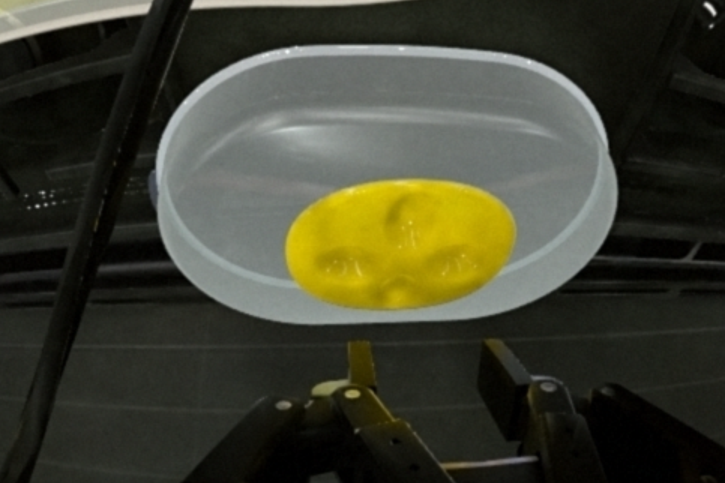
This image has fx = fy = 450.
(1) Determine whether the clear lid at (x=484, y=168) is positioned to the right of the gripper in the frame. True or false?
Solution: True
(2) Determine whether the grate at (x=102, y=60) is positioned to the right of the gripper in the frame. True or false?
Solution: False
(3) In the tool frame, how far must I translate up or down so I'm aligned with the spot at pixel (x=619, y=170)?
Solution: 8.2 cm up
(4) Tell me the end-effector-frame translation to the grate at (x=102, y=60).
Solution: 13.1 cm left, 12.5 cm up and 2.4 cm forward
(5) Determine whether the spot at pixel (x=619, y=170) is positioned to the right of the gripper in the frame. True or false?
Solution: True
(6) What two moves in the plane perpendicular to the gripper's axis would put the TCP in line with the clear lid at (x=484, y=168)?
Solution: 2.5 cm right and 7.4 cm up
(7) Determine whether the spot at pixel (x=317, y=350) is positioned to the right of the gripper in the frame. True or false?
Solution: False
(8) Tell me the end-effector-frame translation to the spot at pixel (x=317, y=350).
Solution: 4.7 cm left, 5.4 cm down and 14.1 cm forward
